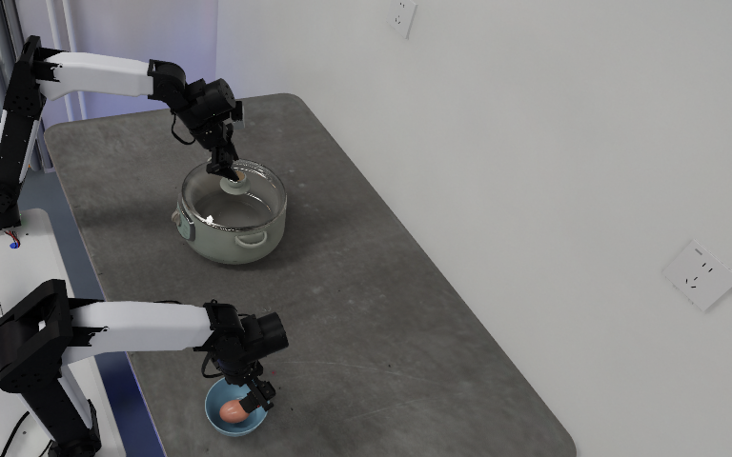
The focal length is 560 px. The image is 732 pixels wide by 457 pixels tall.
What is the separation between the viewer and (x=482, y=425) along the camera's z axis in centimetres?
118.8

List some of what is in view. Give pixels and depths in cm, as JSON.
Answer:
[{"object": "grey-green pot", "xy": [252, 248], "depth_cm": 128.0}]

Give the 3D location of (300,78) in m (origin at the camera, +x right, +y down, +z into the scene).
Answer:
(-0.216, -0.496, 1.837)

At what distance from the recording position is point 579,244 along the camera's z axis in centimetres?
107.7

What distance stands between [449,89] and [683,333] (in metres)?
0.688

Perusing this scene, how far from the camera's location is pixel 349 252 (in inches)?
56.63

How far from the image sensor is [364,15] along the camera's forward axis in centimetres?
146.0

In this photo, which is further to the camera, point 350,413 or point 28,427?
point 350,413

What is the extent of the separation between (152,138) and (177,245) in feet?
1.325

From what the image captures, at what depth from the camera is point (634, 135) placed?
0.929 meters

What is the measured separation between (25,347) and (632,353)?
0.984 metres

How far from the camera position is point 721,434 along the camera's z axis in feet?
3.073

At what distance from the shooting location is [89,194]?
1.376 metres

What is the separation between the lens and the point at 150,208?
4.563ft

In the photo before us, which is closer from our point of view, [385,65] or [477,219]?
[477,219]

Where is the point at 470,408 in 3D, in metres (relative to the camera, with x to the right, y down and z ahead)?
(0.227, 0.392, 1.208)

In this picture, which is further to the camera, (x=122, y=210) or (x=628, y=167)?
(x=122, y=210)

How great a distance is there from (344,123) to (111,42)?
3.564 feet
